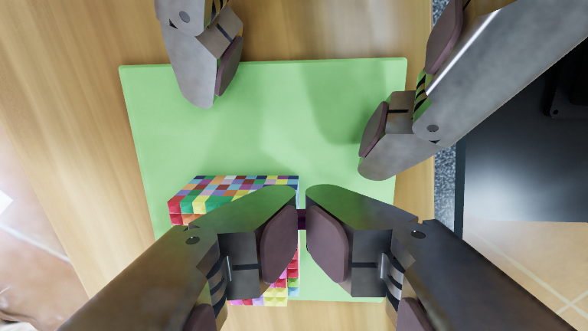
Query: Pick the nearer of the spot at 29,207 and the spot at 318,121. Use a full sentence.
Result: Of the spot at 29,207 and the spot at 318,121, the shallower in depth is the spot at 318,121.
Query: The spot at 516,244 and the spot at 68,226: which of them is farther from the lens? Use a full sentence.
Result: Out of the spot at 516,244 and the spot at 68,226, the one further from the camera is the spot at 516,244.
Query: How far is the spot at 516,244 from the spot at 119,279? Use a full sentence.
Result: Measured in 3D, the distance from the spot at 516,244 to the spot at 119,279 is 965 mm.
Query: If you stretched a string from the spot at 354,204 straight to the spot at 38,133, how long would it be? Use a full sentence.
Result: The real-world distance between the spot at 354,204 and the spot at 38,133 is approximately 249 mm.
